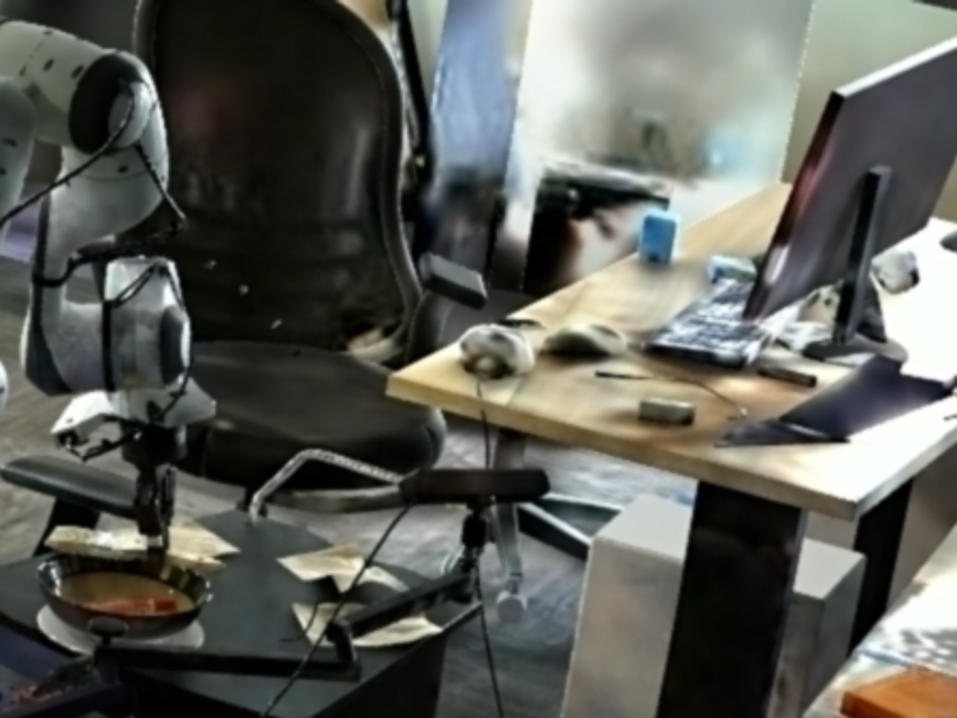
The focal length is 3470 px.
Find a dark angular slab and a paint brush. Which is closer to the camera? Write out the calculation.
Dark angular slab: pixel (855, 401), depth ≈ 489.0 cm
Paint brush: pixel (120, 544), depth ≈ 400.1 cm
Compare the depths: 400.1 < 489.0
Closer: paint brush
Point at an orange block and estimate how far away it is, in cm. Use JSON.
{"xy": [932, 697], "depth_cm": 443.0}
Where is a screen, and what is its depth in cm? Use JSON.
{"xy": [849, 169], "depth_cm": 513.8}
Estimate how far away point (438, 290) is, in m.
5.585
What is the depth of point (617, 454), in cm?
482.1
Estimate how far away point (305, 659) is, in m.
3.366
